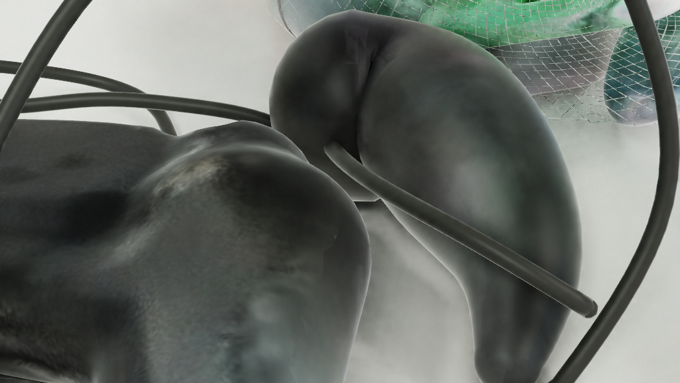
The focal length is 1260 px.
Relative to the camera, is the point at x=121, y=360 nearer than the point at x=386, y=362? (Y/N) -> Y
Say which is more distant from the camera: the point at x=89, y=0 or the point at x=287, y=56. -> The point at x=287, y=56
how far apart the point at x=386, y=362 and the point at x=262, y=256
No need to be exact. Don't use digits. -> Six centimetres
Compute the norm of the vector from the point at x=121, y=360 to the point at x=180, y=178. No need to be exact. Don't use digits. -> Four centimetres
Give me the range from the camera to the point at x=180, y=178. No need to be exact. Don't use digits. -> Twenty-three centimetres
Is the point at x=262, y=256 less than 40 centimetres away from where the picture was taken? (Y/N) -> Y
Find the distance between the point at x=420, y=73 and the camera. No need to be exact. Don't use digits. -> Twenty-eight centimetres
